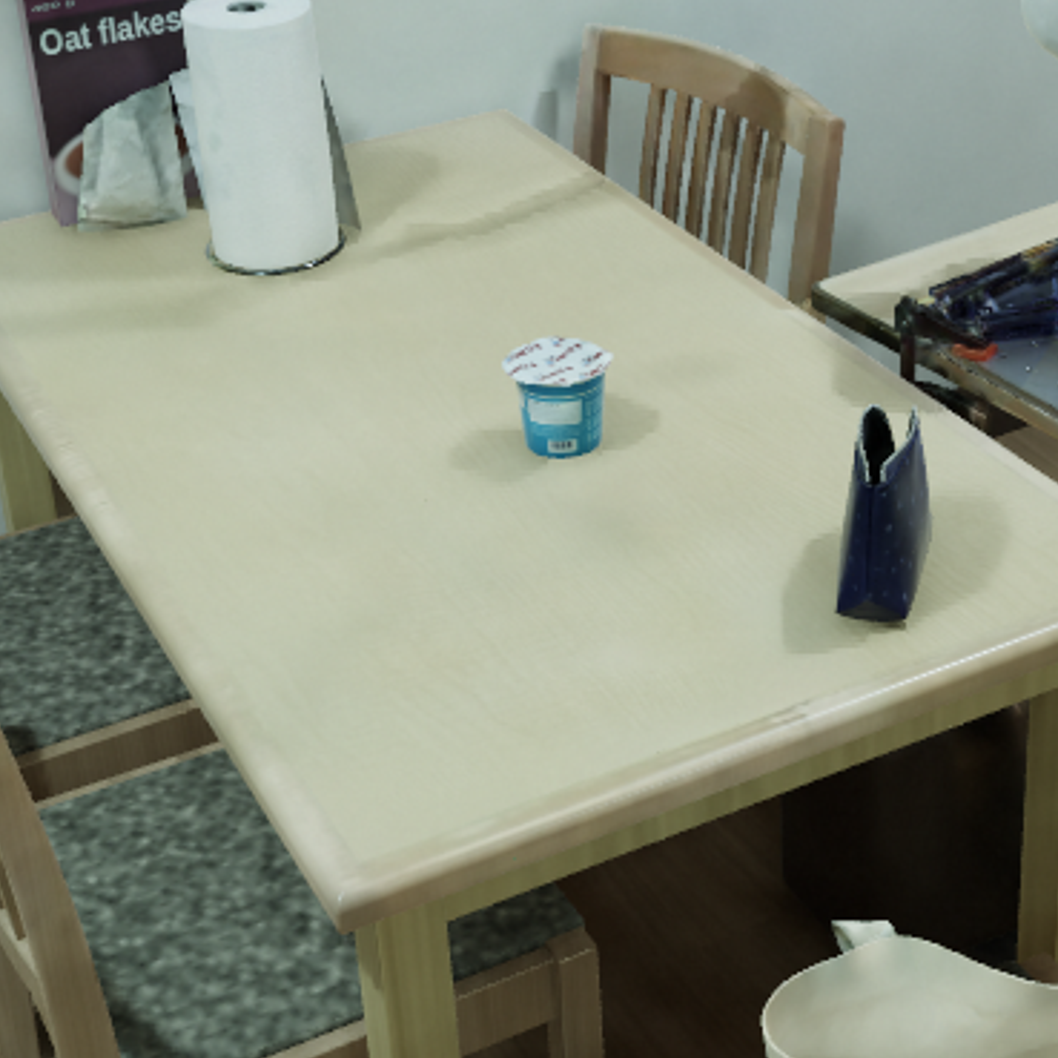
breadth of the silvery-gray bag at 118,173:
0.11 m.
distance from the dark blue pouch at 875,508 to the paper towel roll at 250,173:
0.92 m.
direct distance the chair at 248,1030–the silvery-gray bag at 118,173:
1.04 m.
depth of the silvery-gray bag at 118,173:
2.52 m.
